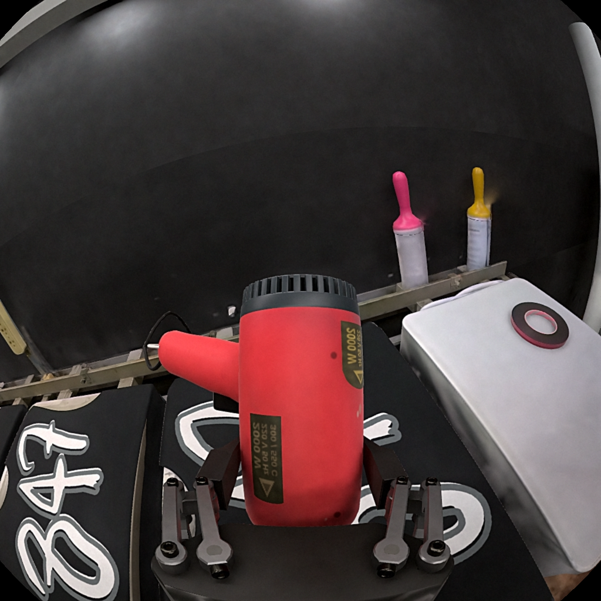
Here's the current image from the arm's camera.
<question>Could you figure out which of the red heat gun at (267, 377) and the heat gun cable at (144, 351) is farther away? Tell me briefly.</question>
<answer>Looks like the heat gun cable.</answer>
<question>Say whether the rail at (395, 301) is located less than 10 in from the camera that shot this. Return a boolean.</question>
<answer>false</answer>
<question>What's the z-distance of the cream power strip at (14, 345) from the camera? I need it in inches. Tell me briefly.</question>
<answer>Around 16.8 in.</answer>
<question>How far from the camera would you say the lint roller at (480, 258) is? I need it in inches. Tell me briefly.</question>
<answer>Around 23.9 in.</answer>
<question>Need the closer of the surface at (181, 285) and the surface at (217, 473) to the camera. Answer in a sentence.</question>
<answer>The closer one is the surface at (217, 473).</answer>
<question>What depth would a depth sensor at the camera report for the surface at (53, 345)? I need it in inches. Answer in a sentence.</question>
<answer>The depth is 21.0 in.</answer>
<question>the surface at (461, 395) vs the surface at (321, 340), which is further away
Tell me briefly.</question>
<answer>The surface at (461, 395), by depth.</answer>
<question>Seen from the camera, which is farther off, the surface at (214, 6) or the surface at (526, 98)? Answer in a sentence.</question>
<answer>The surface at (526, 98) lies farther out.</answer>
